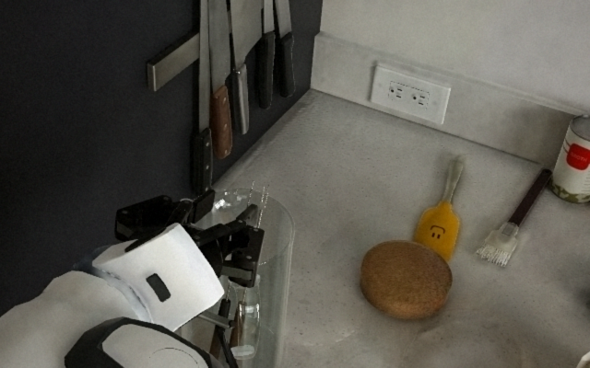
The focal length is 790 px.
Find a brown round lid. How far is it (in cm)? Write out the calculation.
Pixel: (418, 281)
Edges: (359, 279), (452, 279)
Size in pixels = 452 - 359 = 93 px
Real size ≈ 11.7 cm
Depth = focal length · real size / size in pixels = 790 · 11.7 / 93 = 99.4 cm
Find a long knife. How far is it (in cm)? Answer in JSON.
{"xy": [199, 181], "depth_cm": 106.4}
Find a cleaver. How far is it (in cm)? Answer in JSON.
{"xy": [248, 12], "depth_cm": 103.2}
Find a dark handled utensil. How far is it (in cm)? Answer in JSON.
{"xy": [501, 247], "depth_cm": 107.1}
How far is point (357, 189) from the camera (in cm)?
116.5
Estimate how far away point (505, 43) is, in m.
1.189
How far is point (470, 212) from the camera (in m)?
1.141
